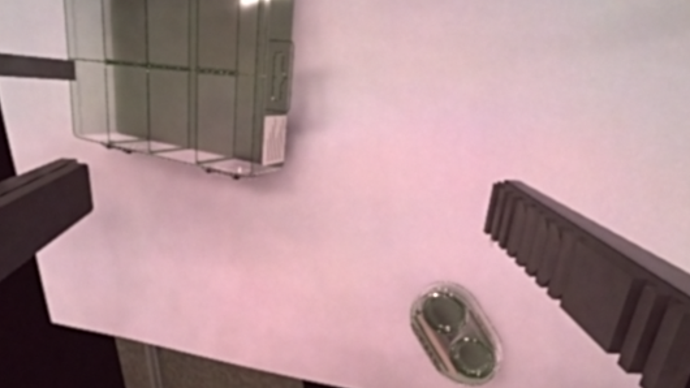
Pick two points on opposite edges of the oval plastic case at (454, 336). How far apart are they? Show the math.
Real span ≈ 4.3 cm
Opposite edges: (425, 355), (486, 316)
Span in the image = sqrt((486 - 425)^2 + (355 - 316)^2) = 72 px
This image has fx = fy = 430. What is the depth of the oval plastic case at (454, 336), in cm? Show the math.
Depth = focal length * real span / span in the image = 430 * 4.3 / 72 = 25.7 cm
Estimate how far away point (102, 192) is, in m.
0.428
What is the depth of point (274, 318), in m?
0.343
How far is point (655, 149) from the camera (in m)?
0.199
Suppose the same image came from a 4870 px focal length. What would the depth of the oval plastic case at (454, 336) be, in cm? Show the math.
Depth = focal length * real span / span in the image = 4870 * 4.3 / 72 = 290.8 cm
